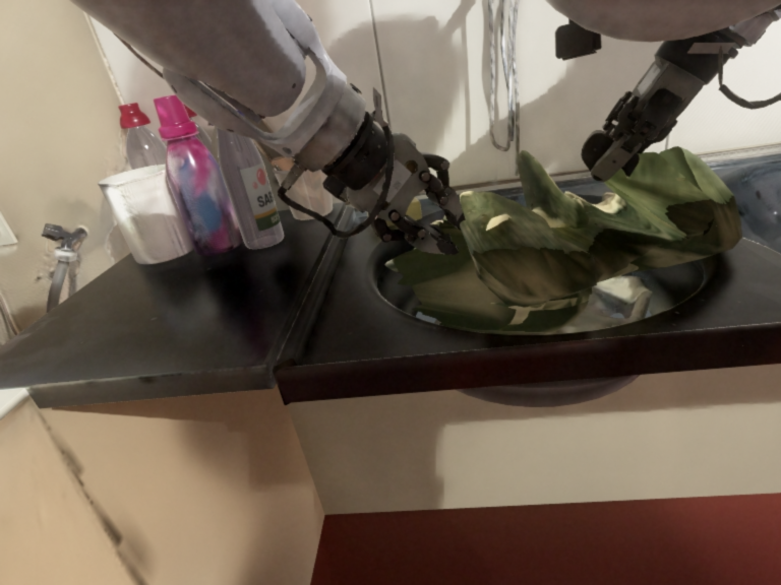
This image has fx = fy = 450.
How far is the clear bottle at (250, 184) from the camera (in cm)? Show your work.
Physical size ≈ 6.4 cm
Edges: (227, 192), (268, 179)
Apparent size = sqrt((268 - 227)^2 + (192 - 179)^2) = 43 px
Distance = focal length * physical size / apparent size = 450 * 6.4 / 43 = 67.0 cm
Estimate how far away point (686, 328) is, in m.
0.427
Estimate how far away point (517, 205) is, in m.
0.457
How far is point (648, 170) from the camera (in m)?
0.499
